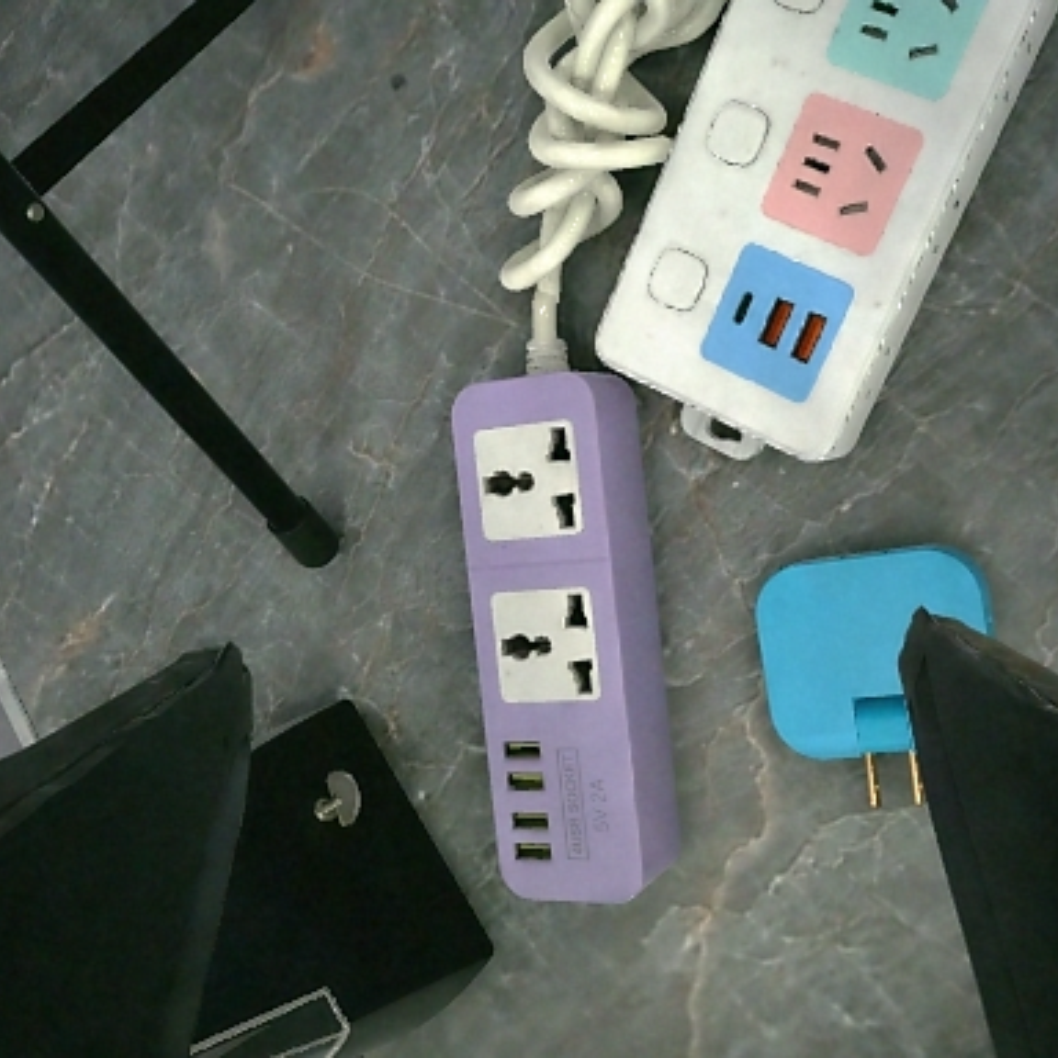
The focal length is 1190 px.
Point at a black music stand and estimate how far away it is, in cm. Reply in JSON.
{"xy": [136, 78], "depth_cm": 32.1}
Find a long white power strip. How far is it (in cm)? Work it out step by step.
Pixel: (789, 216)
Edge pixels: (678, 127), (944, 251)
Size in the image = √((944 - 678)² + (251 - 127)²) = 293 px
Physical size ≈ 8.1 cm
Depth = focal length × physical size / size in the image = 1190 × 8.1 / 293 = 32.9 cm
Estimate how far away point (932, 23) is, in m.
0.300
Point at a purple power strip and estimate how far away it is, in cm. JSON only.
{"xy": [552, 709], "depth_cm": 35.6}
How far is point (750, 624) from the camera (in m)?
0.363
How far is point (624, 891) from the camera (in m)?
0.351
